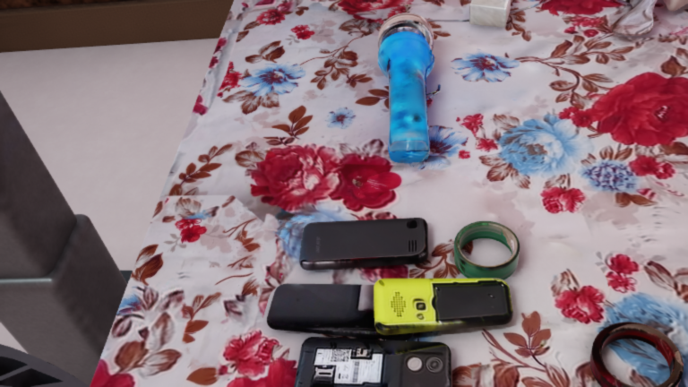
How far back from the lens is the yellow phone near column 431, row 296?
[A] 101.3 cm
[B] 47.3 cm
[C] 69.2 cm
B

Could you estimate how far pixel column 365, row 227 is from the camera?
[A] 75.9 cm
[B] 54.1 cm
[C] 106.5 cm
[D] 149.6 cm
B

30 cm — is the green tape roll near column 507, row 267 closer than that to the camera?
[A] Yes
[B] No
B

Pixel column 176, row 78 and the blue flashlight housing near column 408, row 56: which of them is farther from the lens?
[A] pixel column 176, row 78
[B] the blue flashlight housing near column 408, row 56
A

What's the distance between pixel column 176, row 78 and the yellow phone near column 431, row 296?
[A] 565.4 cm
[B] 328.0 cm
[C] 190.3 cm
C

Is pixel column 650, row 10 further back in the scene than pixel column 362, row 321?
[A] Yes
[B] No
A

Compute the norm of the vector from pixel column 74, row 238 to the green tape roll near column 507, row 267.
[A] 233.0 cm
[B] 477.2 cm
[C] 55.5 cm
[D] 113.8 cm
C

